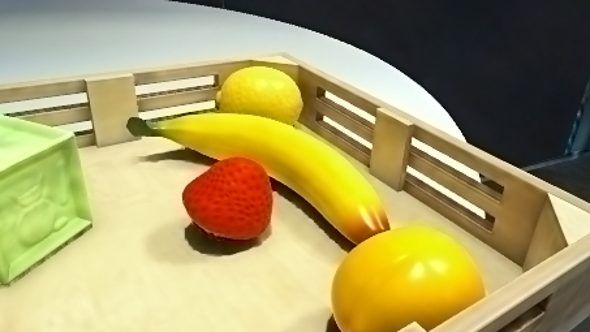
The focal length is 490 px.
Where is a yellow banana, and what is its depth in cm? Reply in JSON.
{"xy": [228, 132], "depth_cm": 31.7}
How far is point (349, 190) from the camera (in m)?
0.264
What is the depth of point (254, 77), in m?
0.349
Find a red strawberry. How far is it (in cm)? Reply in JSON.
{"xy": [244, 205], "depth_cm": 24.2}
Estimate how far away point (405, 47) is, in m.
1.450
